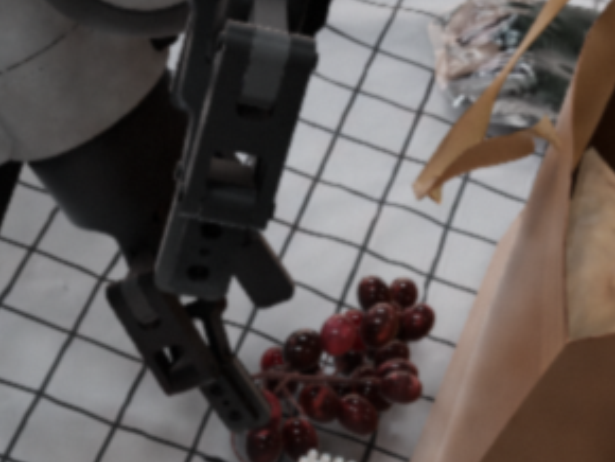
Is the spot at pixel (x=90, y=240) at less than 60 centimeters from the camera? Answer in JSON.
Answer:
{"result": false}
Figure out whether the spot at pixel (x=599, y=393) or the spot at pixel (x=596, y=229) is nearer the camera. Answer in JSON.
Answer:
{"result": "spot at pixel (x=599, y=393)"}
how about the spot at pixel (x=1, y=130), is it farther than 200 centimeters from the camera
Answer in JSON.
Answer:
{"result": false}
Depth to the spot at pixel (x=160, y=340), please. (in centimetres) Answer in JSON.
Answer:
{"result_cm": 105.0}
The spot at pixel (x=599, y=393) and the spot at pixel (x=331, y=331): distance in centimetres? Answer in JSON.
Answer:
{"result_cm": 29.4}
Let me know the depth of the spot at pixel (x=382, y=420). (in centimetres) Answer in JSON.
Answer:
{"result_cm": 118.4}
How far is the spot at pixel (x=331, y=331) from me, looking through this camera in centimetres? Answer in JSON.
Answer:
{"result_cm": 114.7}
